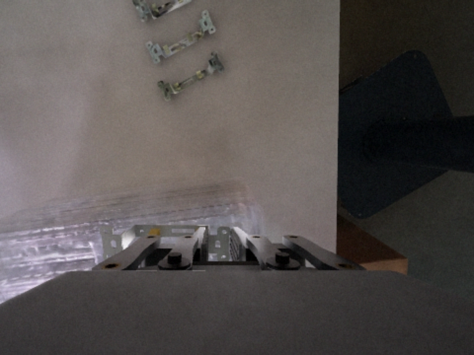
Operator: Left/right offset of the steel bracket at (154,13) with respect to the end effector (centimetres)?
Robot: left: 9.3
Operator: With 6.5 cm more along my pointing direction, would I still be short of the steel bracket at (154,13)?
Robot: Yes
